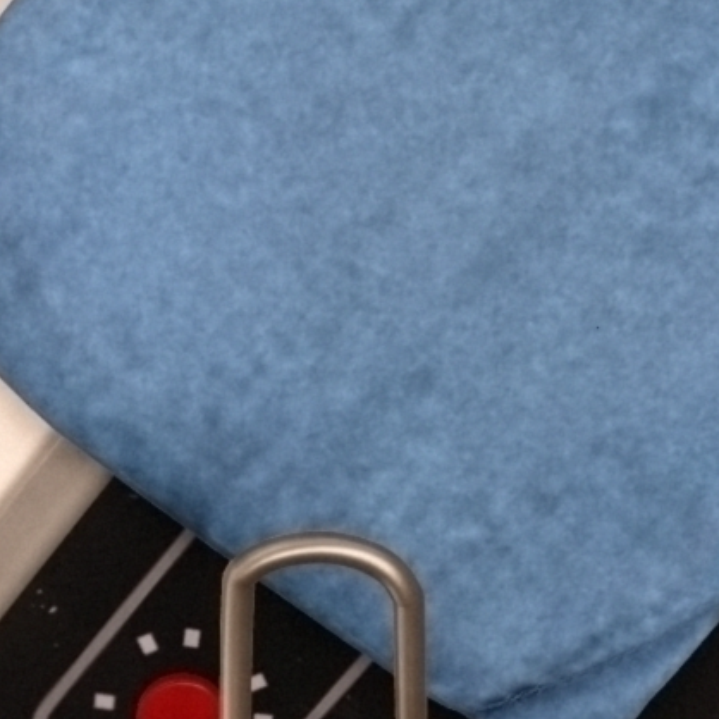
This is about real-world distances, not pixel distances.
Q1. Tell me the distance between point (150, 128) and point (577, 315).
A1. 0.052 m

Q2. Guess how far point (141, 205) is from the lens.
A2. 0.149 m

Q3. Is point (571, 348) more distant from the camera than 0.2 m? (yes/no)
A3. No

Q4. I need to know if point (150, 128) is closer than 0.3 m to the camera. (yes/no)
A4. Yes

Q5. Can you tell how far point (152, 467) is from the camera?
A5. 0.153 m

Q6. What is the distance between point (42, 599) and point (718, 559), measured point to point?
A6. 0.082 m

